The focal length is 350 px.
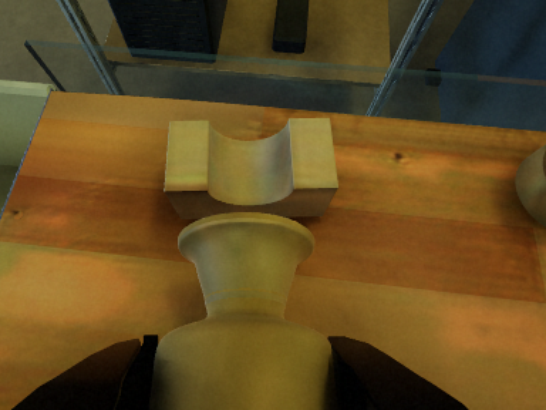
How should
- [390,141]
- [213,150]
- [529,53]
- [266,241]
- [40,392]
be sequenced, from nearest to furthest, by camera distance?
[40,392] < [266,241] < [213,150] < [390,141] < [529,53]

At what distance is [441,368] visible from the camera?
0.429ft

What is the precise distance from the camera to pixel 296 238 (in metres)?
0.099

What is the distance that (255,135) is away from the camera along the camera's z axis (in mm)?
163

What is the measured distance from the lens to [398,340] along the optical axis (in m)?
0.133

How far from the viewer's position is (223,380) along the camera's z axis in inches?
2.77

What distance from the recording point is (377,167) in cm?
16.0

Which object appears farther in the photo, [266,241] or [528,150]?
[528,150]

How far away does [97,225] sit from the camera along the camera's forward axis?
0.143 meters

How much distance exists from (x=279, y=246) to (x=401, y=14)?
3.439 ft

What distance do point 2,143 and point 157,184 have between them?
14.6cm

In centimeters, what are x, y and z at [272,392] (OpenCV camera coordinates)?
(0.0, 3.7, 7.0)

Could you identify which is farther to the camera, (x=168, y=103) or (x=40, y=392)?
(x=168, y=103)

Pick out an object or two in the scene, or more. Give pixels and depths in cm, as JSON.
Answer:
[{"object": "short hollow cylinder", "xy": [536, 185], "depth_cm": 14.7}, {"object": "arch block", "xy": [277, 164], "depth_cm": 13.5}]

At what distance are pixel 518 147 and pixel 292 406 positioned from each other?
15.9 centimetres

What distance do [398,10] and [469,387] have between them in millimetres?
1041

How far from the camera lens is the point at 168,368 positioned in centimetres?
7.7

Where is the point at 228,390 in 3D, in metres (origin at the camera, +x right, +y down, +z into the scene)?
(-0.009, 0.037, 0.069)
